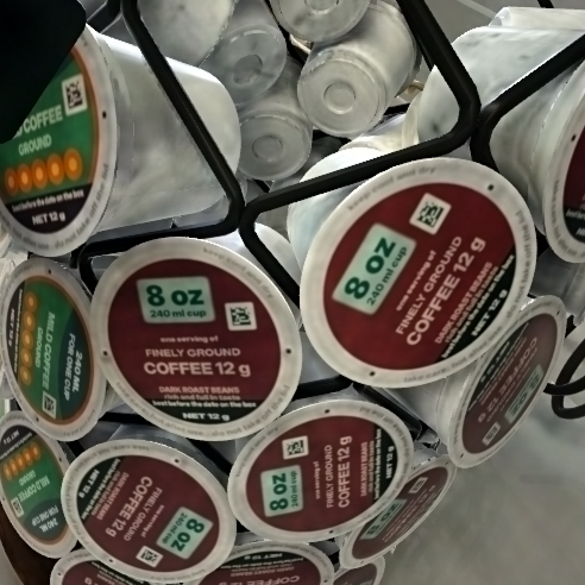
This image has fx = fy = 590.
Question: Which one is more in the foreground, the surface at (458, 543) or the surface at (197, 316)?
Answer: surface at (197, 316)

Question: From where this photo was taken, how far away is the surface at (281, 224)? I need it in millimetres. Leave out the unit.
Answer: 267

Question: What depth does the camera see the surface at (318, 390) at? I need it in millimetres. Leave out the unit.
Answer: 143

Question: Okay, the surface at (331, 516) versus the surface at (372, 207): which one's closer to the camera?
Answer: surface at (372, 207)

Question: distance from camera to the surface at (133, 151)? I need it in millimetres. Leave out the unit.
Answer: 111

